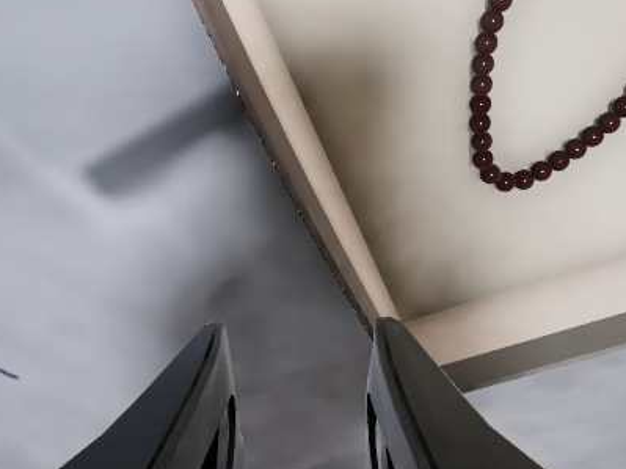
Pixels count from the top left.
measured depth of the surface at (615, 272) ... 6 in
camera distance difference the surface at (540, 460) vs the surface at (567, 123) ... 4 in
the surface at (24, 402) to the surface at (567, 123) straight line ... 8 in
measured distance the surface at (283, 391) to the surface at (540, 460) ... 5 in
